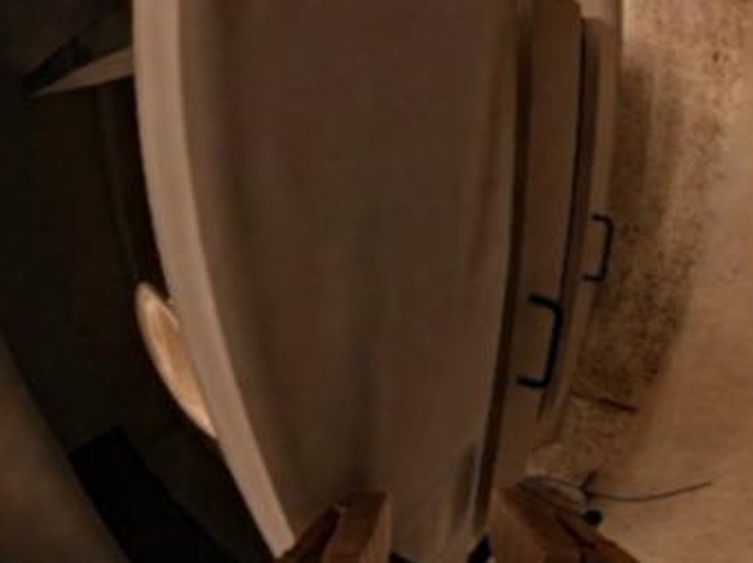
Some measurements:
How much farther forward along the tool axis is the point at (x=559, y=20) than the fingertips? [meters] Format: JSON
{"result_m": 0.16}
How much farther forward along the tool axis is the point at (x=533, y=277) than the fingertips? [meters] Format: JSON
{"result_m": 0.22}
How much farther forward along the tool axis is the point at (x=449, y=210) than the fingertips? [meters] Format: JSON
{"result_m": 0.01}
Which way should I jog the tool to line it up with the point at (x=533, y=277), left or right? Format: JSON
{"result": "right"}
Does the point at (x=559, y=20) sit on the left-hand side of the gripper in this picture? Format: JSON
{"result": false}
